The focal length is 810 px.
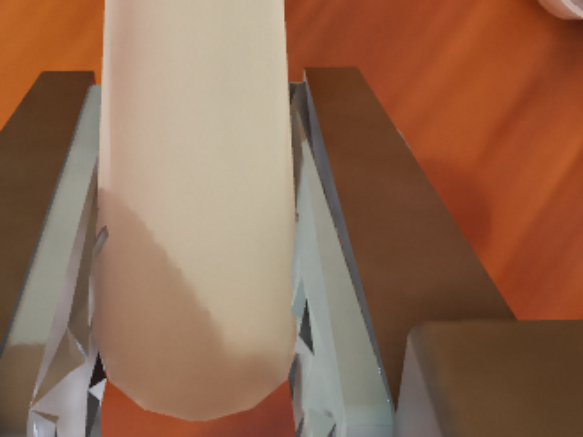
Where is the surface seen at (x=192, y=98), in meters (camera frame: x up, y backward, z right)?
(0.009, -0.057, -0.007)

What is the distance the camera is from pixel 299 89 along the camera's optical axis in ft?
0.21

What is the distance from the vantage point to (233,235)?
0.178 feet

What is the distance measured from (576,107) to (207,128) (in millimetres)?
240

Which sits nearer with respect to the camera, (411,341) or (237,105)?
(411,341)

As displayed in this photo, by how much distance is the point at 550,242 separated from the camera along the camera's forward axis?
10.81 inches

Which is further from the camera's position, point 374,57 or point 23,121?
point 374,57

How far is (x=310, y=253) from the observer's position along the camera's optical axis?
0.153 ft

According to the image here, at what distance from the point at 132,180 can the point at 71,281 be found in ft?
0.04

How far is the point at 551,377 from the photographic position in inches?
1.14

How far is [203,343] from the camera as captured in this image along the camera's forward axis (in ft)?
0.17

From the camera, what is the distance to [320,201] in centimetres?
4.9

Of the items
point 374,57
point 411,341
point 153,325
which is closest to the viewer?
point 411,341

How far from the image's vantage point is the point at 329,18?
0.26 metres

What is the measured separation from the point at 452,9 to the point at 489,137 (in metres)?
0.04

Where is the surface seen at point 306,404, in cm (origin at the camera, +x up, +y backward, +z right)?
(-1.0, -4.2, 0.1)

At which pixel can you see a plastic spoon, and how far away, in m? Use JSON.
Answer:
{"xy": [176, 11], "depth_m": 0.060}

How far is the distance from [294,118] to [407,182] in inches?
0.52
